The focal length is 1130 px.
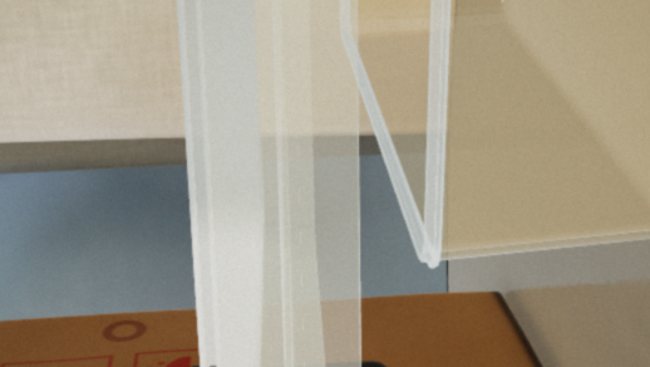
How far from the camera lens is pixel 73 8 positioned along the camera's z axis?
1.533 ft

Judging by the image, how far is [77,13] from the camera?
0.468 m

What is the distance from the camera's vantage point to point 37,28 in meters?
0.469

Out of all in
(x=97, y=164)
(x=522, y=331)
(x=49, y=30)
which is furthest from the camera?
(x=97, y=164)

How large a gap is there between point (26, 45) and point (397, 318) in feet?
0.648

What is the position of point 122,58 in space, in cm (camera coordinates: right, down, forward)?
(-8.6, -5.3, 48.1)

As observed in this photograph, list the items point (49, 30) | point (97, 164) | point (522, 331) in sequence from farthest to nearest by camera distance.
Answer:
point (97, 164), point (49, 30), point (522, 331)

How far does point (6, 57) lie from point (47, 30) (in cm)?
2.1

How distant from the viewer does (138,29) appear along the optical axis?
476mm

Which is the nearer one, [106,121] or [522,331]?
[522,331]

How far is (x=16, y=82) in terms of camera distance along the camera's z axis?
1.572 ft

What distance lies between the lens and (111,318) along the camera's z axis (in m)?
0.404

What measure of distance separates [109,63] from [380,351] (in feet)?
0.612

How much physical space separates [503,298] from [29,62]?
22.1cm

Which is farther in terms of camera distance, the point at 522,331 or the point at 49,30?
the point at 49,30

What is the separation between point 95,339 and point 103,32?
0.480 feet

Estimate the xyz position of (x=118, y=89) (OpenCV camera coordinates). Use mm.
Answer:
(-89, -40, 488)

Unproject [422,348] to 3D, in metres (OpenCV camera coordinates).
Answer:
(0.033, 0.055, 0.376)

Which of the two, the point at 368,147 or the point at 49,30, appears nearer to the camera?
the point at 49,30

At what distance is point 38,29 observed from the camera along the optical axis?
1.539 feet

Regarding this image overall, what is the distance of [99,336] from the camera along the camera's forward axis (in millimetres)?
391

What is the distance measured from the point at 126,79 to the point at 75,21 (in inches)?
1.29

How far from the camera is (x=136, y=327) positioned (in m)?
0.396
